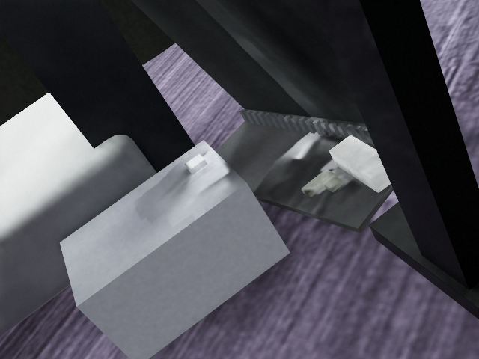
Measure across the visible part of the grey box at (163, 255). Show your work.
Actual size: about 28.0 cm
Edges: (85, 314), (251, 190)
Size in the image = sqrt((251 - 85)^2 + (314 - 190)^2) = 207 px
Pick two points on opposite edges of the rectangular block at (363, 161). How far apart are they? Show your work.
Actual size: about 5.3 cm
Edges: (353, 176), (372, 148)
Size in the image = sqrt((372 - 353)^2 + (176 - 148)^2) = 34 px
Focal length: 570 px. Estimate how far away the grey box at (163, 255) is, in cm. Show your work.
Distance = focal length * actual size / size in the image = 570 * 28.0 / 207 = 77.1 cm
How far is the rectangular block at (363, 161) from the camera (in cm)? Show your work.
Distance = focal length * actual size / size in the image = 570 * 5.3 / 34 = 88.9 cm
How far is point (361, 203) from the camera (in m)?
0.859
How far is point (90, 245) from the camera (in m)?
0.853
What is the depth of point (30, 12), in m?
0.805
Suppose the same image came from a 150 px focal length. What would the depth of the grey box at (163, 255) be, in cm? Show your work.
Distance = focal length * actual size / size in the image = 150 * 28.0 / 207 = 20.3 cm
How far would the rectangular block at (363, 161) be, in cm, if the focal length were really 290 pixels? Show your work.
Distance = focal length * actual size / size in the image = 290 * 5.3 / 34 = 45.2 cm
